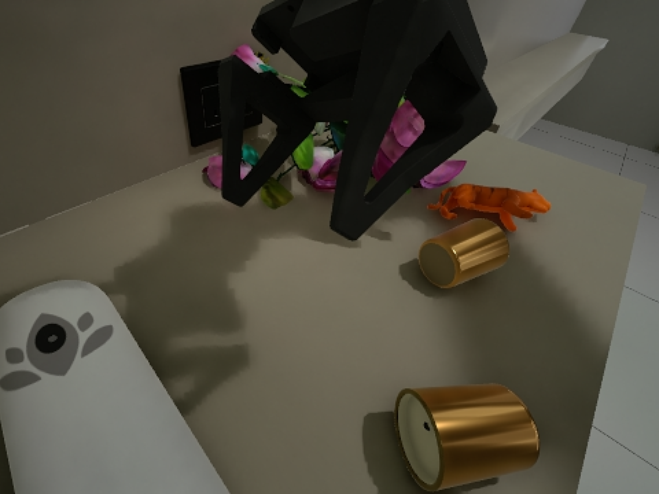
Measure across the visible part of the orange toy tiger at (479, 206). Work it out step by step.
Real span: about 12.9 cm
Opposite edges: (437, 203), (546, 212)
Span in the image = sqrt((546 - 437)^2 + (212 - 203)^2) = 109 px
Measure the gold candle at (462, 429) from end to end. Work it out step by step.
Real span: about 7.7 cm
Opposite edges: (398, 444), (531, 415)
Span in the image = sqrt((531 - 398)^2 + (444 - 415)^2) = 136 px
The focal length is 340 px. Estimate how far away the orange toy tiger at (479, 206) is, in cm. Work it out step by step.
Distance from the camera = focal length * real span / span in the image = 340 * 12.9 / 109 = 40.2 cm
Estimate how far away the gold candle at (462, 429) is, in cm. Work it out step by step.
Distance from the camera = focal length * real span / span in the image = 340 * 7.7 / 136 = 19.2 cm
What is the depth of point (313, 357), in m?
0.260
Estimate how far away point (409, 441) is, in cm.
21.8
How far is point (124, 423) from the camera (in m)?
0.162
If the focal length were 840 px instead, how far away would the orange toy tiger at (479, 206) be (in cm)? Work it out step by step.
Distance from the camera = focal length * real span / span in the image = 840 * 12.9 / 109 = 99.4 cm
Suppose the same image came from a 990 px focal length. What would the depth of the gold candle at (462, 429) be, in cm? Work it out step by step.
Distance from the camera = focal length * real span / span in the image = 990 * 7.7 / 136 = 56.1 cm
